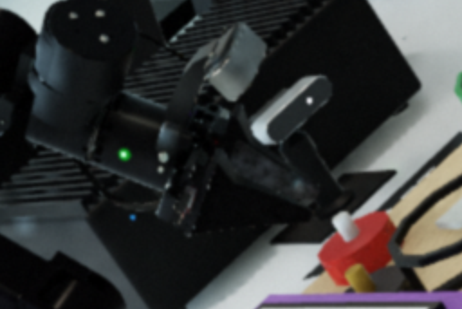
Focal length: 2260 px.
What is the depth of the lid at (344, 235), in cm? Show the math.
Physical size ≈ 5.6 cm
Endpoints: (317, 254), (382, 211)
Size in pixels = √((382 − 317)² + (254 − 211)²) = 78 px
Depth = focal length × physical size ÷ size in pixels = 2260 × 5.6 ÷ 78 = 162.3 cm
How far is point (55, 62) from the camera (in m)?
1.536
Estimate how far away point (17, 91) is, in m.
1.579
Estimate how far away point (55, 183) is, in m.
2.040
